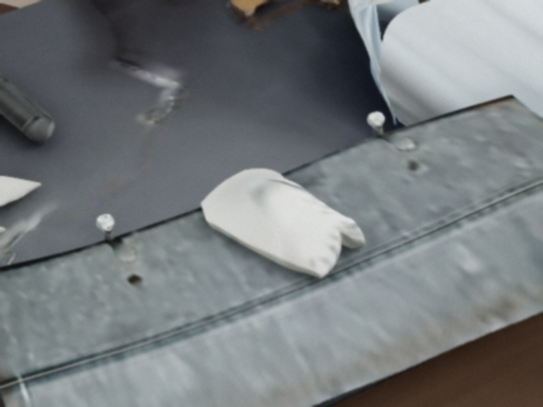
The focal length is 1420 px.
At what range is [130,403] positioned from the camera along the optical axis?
1.771 feet

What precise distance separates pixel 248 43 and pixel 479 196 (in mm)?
244

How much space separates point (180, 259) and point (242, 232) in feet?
0.09

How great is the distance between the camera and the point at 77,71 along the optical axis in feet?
2.62

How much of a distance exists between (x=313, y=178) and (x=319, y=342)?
90 mm

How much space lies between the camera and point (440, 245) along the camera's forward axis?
1.900 feet

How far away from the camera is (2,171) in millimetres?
742

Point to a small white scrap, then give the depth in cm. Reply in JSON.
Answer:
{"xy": [295, 229], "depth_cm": 57.6}

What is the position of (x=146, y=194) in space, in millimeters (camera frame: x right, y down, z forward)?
(-62, -5, 713)

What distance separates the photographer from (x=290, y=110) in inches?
29.50

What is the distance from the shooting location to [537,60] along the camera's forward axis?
2.089 ft

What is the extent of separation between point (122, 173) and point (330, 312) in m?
0.20

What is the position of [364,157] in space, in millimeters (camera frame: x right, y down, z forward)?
(41, -20, 622)

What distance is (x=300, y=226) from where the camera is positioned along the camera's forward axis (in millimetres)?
577

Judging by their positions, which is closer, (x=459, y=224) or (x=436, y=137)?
(x=459, y=224)

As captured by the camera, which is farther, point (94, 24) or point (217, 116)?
point (94, 24)

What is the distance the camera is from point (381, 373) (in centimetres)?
54.4

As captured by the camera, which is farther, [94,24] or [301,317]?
[94,24]
